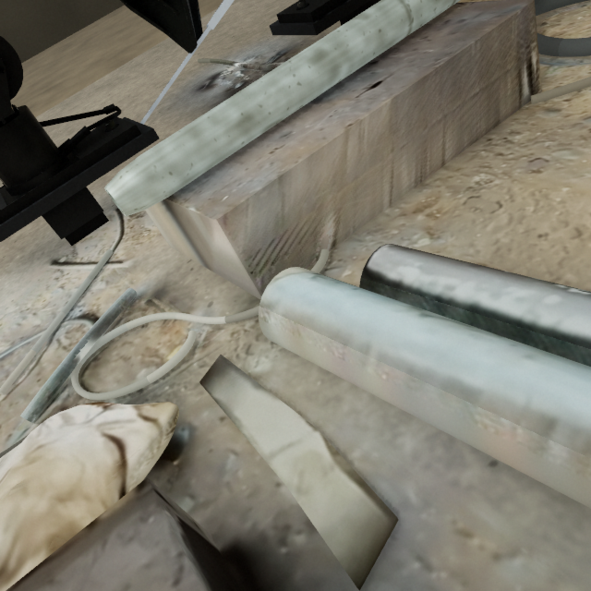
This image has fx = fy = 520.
- range to the light grey cable seen at column 33, row 351 (inches): 16
- the beige-grey strip seen at column 350, row 530 camera range (inches): 9
- foreground pick, point column 389, row 133 vs point column 155, row 500: point column 155, row 500
- the beige-grey strip seen at column 350, row 530 ↔ point column 80, row 407 distance (inches): 6
- Euclidean distance the pale green-white pipe seen at column 329, row 66 to the light grey cable seen at column 33, row 351 (inches): 12
- distance camera to the pale green-white pipe seen at column 329, row 66 (inches): 15
